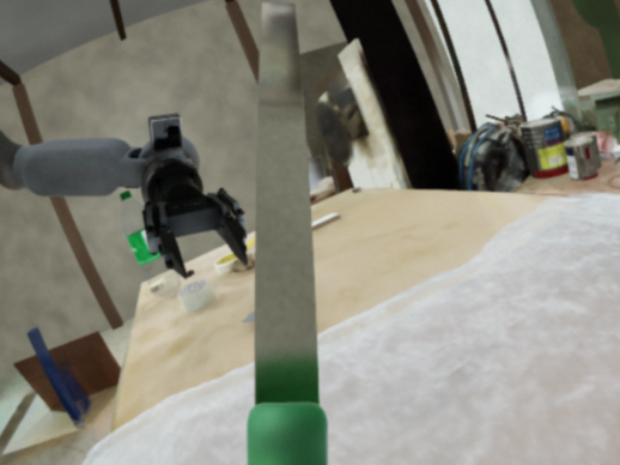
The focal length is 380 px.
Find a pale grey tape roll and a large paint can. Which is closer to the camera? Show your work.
Pale grey tape roll: pixel (188, 299), depth ≈ 80.7 cm
Large paint can: pixel (539, 144), depth ≈ 99.5 cm
Compare the depths: 80.7 < 99.5
Closer: pale grey tape roll
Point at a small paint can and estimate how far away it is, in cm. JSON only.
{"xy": [585, 151], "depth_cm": 83.1}
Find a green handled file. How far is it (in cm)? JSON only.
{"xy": [292, 428], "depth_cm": 9.7}
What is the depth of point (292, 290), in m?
0.12
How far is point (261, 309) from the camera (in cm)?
12.3
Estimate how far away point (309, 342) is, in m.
0.12
